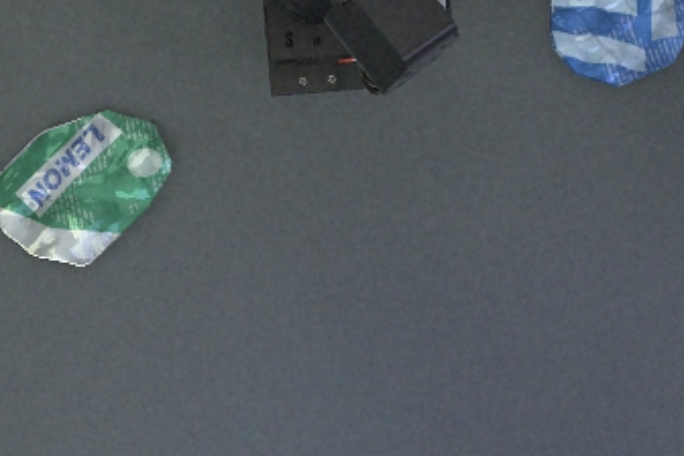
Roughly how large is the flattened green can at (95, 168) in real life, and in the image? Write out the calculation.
Actual span ≈ 14.0 cm
Opposite edges: (20, 244), (144, 120)
Span in pixels = √((144 − 20)² + (244 − 120)²) = 175 px
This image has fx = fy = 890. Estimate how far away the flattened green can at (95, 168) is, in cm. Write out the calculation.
Distance = focal length × actual span / span in pixels = 890 × 14.0 / 175 = 71.2 cm
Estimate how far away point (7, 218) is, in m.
0.709
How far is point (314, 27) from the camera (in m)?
0.609
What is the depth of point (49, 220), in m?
0.703
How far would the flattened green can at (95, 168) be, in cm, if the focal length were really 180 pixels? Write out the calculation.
Distance = focal length × actual span / span in pixels = 180 × 14.0 / 175 = 14.4 cm
